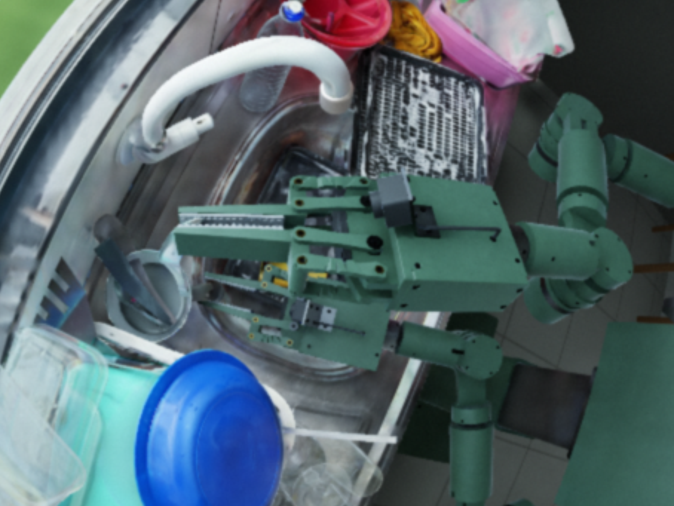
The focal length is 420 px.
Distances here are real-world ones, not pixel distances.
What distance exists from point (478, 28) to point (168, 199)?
0.63 metres

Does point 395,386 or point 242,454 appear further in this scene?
point 395,386

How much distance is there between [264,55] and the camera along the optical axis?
240 millimetres

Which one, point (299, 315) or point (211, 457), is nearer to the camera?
point (211, 457)

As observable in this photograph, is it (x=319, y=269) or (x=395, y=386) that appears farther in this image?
(x=395, y=386)

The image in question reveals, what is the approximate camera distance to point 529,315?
6.186ft

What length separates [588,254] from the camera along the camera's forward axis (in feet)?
0.99

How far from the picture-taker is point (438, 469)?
162.8 cm

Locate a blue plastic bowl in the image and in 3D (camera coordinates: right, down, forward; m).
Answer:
(227,448), at (-0.100, 0.174, 0.340)

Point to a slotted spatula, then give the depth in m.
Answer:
[77, 325], 0.378 m

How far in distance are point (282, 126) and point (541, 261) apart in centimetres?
50.4

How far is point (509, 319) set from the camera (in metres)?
1.84

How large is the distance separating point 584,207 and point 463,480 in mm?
381

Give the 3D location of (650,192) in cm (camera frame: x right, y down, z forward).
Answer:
(49.2, -11.2, 53.2)

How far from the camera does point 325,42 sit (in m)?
0.55

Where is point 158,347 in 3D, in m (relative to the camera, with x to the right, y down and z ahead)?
(-0.197, 0.100, 0.423)

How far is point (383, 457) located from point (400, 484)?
3.770 ft

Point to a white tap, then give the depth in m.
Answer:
[313, 58], 0.243 m

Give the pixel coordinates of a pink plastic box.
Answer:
(471, 49)

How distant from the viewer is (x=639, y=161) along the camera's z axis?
513 millimetres

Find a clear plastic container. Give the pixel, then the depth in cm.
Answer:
(24, 490), 21.3 cm

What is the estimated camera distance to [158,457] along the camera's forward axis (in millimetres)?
288
